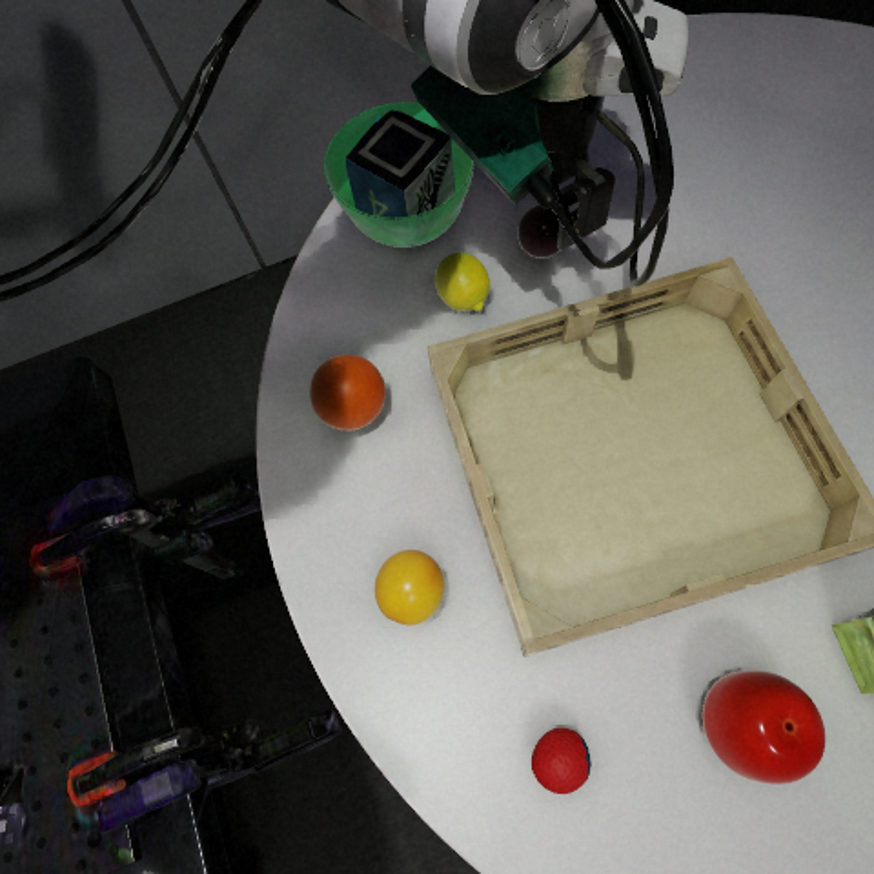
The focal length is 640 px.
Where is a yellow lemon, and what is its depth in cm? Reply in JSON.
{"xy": [465, 272], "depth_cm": 62.5}
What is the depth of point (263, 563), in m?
1.352
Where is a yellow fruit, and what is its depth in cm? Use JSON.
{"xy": [408, 585], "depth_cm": 51.0}
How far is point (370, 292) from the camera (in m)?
0.687
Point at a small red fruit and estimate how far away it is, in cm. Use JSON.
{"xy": [550, 767], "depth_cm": 47.0}
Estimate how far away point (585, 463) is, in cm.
59.2
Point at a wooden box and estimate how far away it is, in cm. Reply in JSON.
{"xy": [645, 507], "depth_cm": 57.3}
